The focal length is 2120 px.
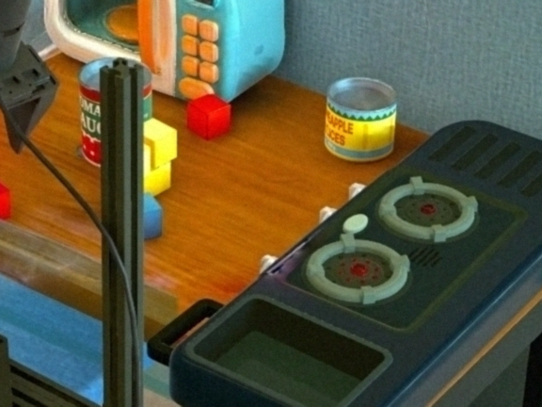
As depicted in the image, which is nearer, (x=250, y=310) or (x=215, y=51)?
(x=250, y=310)

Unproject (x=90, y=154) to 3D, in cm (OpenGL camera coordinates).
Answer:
(-16.6, 4.5, -195.0)

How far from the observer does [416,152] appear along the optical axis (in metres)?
1.911

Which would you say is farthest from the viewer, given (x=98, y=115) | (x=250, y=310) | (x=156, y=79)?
(x=156, y=79)

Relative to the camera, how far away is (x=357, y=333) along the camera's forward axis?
168.0 centimetres

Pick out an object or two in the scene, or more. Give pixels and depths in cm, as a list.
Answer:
- red block (214,117): 198.7 cm
- toy stove (435,300): 172.5 cm

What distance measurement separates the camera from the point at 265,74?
2060 mm

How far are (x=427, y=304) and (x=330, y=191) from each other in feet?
0.791

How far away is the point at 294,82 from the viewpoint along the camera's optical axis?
2.097 m

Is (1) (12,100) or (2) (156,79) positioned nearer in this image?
(1) (12,100)

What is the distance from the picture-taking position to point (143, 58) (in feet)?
6.670

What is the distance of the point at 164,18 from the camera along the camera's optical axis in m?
2.013

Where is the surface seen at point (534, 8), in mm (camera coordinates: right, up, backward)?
(236, 174, -1889)

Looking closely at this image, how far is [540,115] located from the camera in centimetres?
193.8

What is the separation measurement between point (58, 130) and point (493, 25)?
0.421 m

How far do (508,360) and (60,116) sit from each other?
49.6 centimetres

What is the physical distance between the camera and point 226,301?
1.784 meters

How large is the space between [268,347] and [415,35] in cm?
40.7
